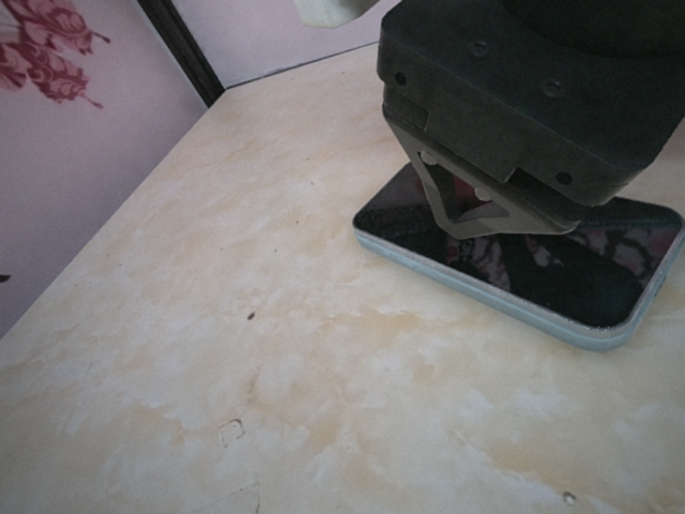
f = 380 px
pixel (106, 490) vs the grey-blue phone case located at (530, 317) closest:
the grey-blue phone case located at (530, 317)
nearer of pixel (453, 508) and pixel (443, 411):
pixel (453, 508)
greater camera distance (pixel (599, 91), pixel (326, 146)):
pixel (326, 146)
pixel (355, 419) depth estimate:
169 millimetres
lens-to-pixel (398, 18) distance:
90 millimetres
d(pixel (355, 419), the grey-blue phone case located at (530, 317)):
87 millimetres
